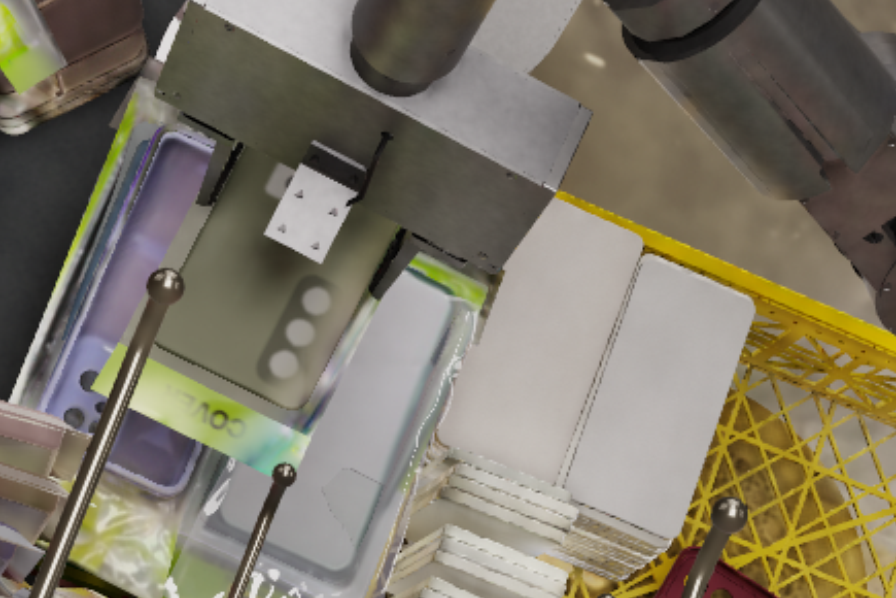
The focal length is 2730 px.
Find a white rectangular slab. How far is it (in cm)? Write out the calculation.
Pixel: (674, 363)
Endpoints: (617, 519), (701, 280)
Apparent size = √((701 - 617)² + (519 - 280)²) = 253 px
Physical size ≈ 14.8 cm
Depth = focal length · physical size / apparent size = 2730 · 14.8 / 253 = 159.7 cm
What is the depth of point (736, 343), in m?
1.561
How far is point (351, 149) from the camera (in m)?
1.121
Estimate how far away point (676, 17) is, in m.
1.021
